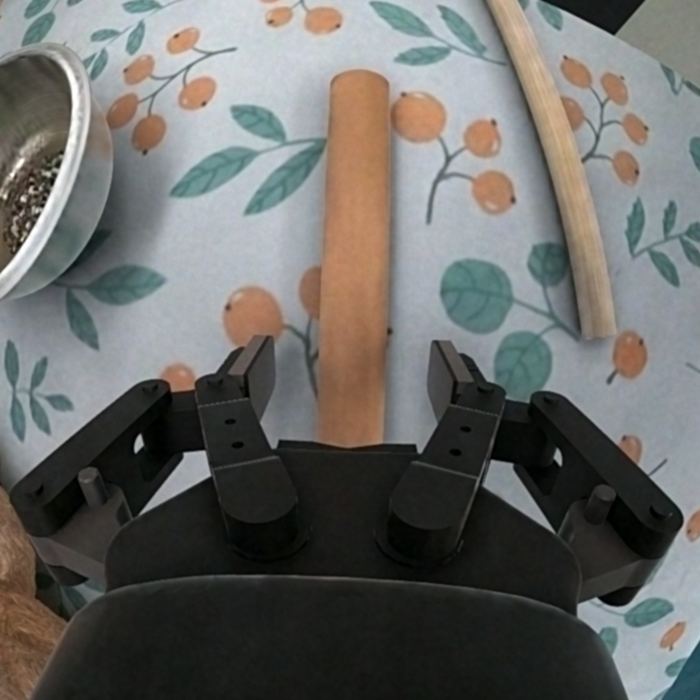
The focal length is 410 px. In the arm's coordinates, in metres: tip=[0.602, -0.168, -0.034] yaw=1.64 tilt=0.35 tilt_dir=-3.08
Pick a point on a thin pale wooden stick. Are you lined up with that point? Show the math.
Thin pale wooden stick: at (567, 169)
Going straight down, the gripper lands at: (351, 358)
Gap right in the picture ~ 0.096 m
Gap up in the picture ~ 0.089 m
Picture right, in the arm's axes = (cos(yaw), sin(yaw)) = (cos(1.64), sin(1.64)) = (-0.069, 0.998)
Picture up, in the arm's axes = (-sin(yaw), cos(yaw)) = (-0.998, -0.069)
Move = gap right * picture right + gap up * picture up = 0.096 * (-0.069, 0.998) + 0.089 * (-0.998, -0.069) = (-0.095, 0.090) m
Goal = tip + move = (0.602, -0.168) + (-0.095, 0.090) = (0.507, -0.078) m
Length of the move = sqrt((-0.095)**2 + 0.090**2) = 0.131 m
Lined up (within 0.02 m)? 0.131 >= 0.02, so no
